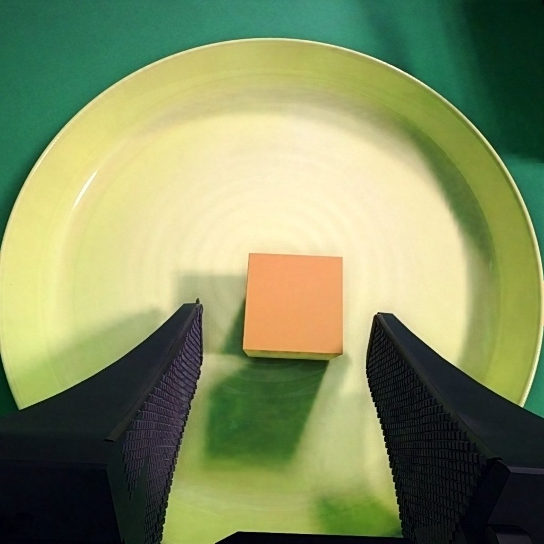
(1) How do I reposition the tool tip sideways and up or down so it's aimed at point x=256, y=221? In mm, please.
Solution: left: 12 mm; up: 21 mm
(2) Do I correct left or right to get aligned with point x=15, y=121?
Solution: left
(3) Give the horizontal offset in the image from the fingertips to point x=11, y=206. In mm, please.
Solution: left: 114 mm
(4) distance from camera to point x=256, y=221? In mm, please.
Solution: approximately 161 mm
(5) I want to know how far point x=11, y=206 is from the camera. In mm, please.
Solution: approximately 166 mm
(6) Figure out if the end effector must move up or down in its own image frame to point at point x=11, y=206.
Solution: up
